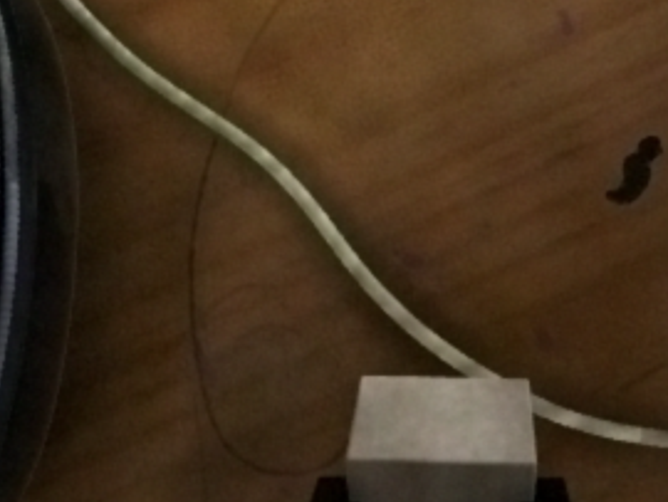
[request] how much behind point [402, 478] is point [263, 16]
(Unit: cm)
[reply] 9.9 cm
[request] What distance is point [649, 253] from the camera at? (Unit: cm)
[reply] 16.9 cm
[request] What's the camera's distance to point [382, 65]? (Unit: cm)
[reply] 18.7 cm
